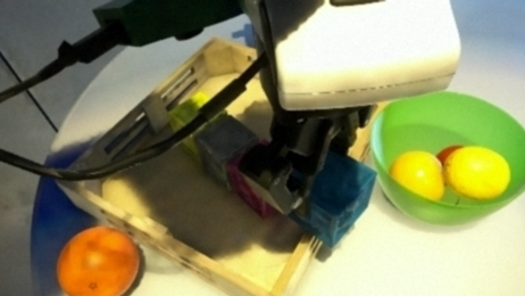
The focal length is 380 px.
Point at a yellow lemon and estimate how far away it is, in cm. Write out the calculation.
Position in the image: (468, 169)
Edges: (476, 147), (476, 200)
Span in pixels = 200 - 147 = 53 px
Actual span ≈ 5.1 cm
Distance = focal length · actual span / span in pixels = 380 · 5.1 / 53 = 36.6 cm
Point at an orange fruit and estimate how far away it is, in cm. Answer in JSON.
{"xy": [92, 262], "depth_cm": 33.4}
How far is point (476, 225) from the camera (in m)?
0.406
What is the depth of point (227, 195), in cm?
44.6
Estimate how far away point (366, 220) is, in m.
0.419
